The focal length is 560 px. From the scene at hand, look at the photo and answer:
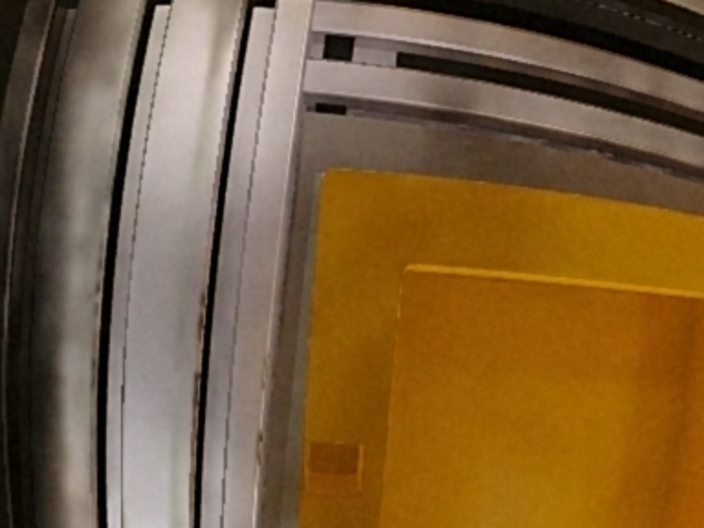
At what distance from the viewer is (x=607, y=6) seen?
0.557ft

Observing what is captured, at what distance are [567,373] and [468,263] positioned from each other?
3.72 inches

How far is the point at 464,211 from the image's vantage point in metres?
0.062

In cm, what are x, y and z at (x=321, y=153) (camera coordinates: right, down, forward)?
(-0.8, -2.9, 14.2)

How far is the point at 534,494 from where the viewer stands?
13.9 centimetres

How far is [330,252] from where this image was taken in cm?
6.1

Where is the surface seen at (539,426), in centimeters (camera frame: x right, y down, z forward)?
(5.1, 4.3, 13.9)

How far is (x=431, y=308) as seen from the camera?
5.47 inches

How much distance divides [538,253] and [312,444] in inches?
1.44

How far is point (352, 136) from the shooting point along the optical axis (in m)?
0.142

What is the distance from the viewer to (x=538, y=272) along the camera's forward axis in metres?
0.062

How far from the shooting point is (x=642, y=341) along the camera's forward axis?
5.56 inches

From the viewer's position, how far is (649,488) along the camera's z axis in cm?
14.1

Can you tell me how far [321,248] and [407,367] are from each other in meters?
0.084

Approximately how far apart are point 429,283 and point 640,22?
11.3 centimetres

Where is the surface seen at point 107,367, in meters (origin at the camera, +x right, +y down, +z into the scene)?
(-0.070, 0.028, 0.146)
